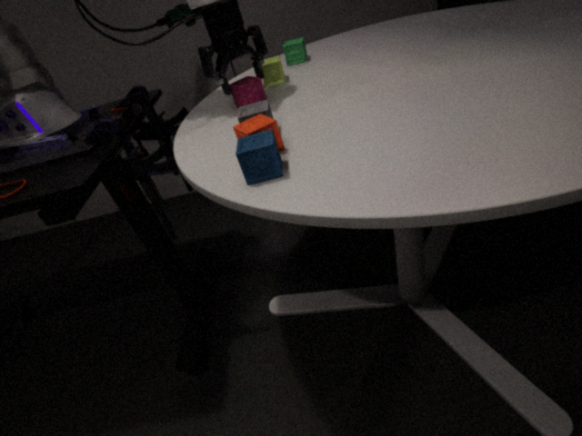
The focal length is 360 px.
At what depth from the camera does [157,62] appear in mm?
1693

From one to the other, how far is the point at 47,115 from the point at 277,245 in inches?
38.19

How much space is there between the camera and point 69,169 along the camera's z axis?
71.6 centimetres

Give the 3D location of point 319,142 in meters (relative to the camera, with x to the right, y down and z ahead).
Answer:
(0.046, -0.123, 0.579)

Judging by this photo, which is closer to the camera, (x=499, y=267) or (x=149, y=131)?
(x=149, y=131)

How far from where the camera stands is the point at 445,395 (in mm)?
935

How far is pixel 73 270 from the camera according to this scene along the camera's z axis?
1812 millimetres

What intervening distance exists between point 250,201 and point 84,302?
4.791ft

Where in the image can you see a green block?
[291, 49]

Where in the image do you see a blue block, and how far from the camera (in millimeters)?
[265, 156], 500 millimeters

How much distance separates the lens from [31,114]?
0.80 m

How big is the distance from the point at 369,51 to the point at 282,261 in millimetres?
865

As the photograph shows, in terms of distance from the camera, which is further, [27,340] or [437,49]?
[27,340]

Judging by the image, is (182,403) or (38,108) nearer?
(38,108)

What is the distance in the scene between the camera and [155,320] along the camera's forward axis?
1.40 metres

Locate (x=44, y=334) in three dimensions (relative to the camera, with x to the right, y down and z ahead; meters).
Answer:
(-1.030, 0.488, 1.492)

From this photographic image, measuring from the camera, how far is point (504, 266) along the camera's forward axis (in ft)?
3.94

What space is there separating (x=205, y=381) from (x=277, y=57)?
981mm

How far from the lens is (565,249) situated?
1.19 m
